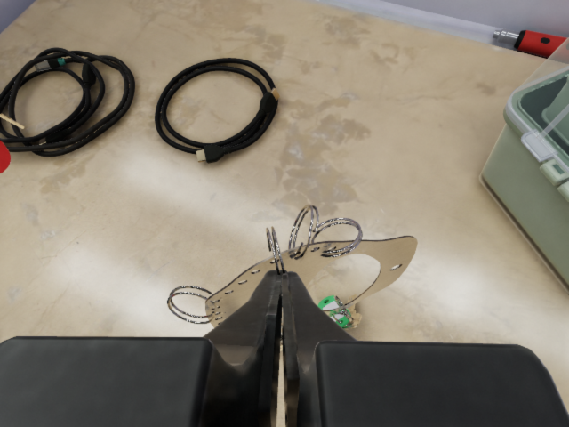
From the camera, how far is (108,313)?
1.267 ft

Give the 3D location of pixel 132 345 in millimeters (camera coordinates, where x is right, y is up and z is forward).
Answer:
(-14, -13, 36)

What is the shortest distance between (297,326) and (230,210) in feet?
1.108

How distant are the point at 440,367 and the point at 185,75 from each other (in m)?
0.540

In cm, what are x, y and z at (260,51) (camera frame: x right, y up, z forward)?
(-3.3, 22.1, 52.0)

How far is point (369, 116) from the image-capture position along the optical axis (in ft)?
1.485

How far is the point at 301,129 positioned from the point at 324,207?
0.353 feet

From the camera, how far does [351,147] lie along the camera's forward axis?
17.22 inches

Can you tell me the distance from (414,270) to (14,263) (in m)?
0.428

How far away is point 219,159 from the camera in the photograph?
0.444m

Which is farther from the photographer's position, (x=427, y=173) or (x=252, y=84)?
(x=252, y=84)

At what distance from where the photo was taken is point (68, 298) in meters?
0.398

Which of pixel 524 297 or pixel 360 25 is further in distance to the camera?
pixel 360 25

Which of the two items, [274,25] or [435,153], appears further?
[274,25]

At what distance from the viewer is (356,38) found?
1.671 ft

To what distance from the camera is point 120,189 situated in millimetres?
449

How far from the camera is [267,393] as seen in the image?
0.081m
